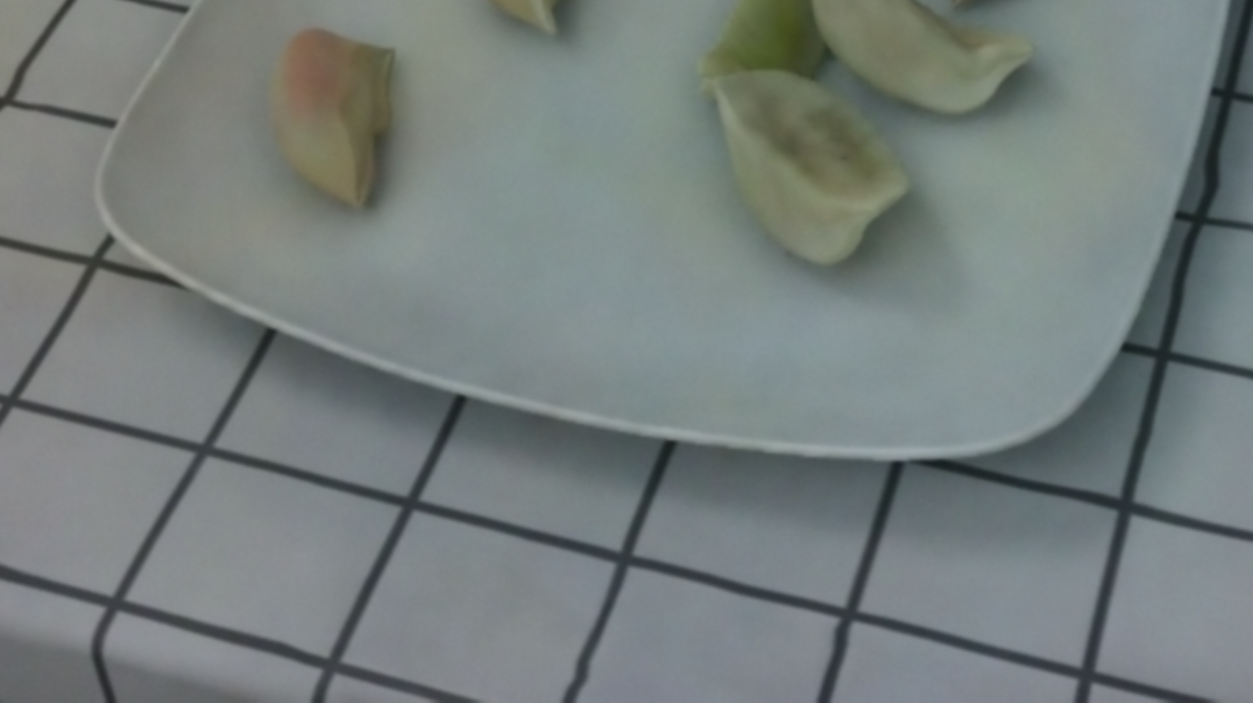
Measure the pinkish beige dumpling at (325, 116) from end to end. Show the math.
Real span ≈ 3.5 cm
Endpoints: (308, 181), (347, 39)
Span in the image = √((347 - 308)² + (181 - 39)²) = 147 px
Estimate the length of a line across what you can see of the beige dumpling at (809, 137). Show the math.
Real span ≈ 3.4 cm
Endpoints: (745, 202), (848, 99)
Span in the image = √((848 - 745)² + (202 - 99)²) = 146 px
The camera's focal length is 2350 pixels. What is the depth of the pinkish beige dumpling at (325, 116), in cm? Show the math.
Depth = focal length · real span / span in the image = 2350 · 3.5 / 147 = 56.0 cm
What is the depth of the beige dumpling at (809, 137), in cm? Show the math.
Depth = focal length · real span / span in the image = 2350 · 3.4 / 146 = 54.7 cm
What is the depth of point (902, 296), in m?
0.51
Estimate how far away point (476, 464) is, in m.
0.49
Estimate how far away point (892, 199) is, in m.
0.49
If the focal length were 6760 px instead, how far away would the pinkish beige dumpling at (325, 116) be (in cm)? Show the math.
Depth = focal length · real span / span in the image = 6760 · 3.5 / 147 = 161.0 cm
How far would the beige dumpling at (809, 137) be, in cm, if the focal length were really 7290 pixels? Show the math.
Depth = focal length · real span / span in the image = 7290 · 3.4 / 146 = 169.8 cm
